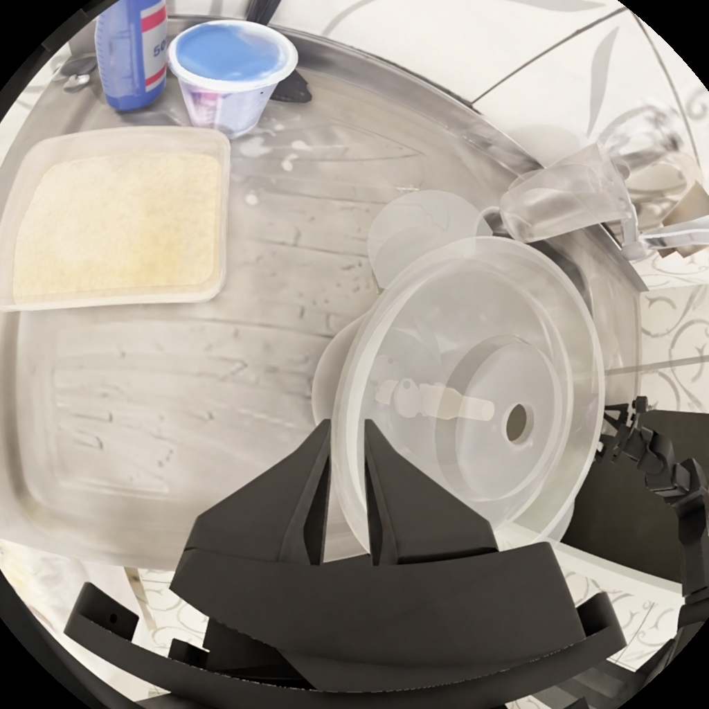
Operator: Say the depth of the plastic cup at pixel (217,84).
Robot: 5.6 inches
Operator: Are the camera and the clear mug at pixel (526,218) separated by more than 30 inches?
Robot: no
Operator: Depth reading at the spot at (626,249)?
Robot: 11.6 inches
Operator: Which of the spot at (678,307) or the spot at (425,602) is the shorter distance from the camera?
Robot: the spot at (425,602)
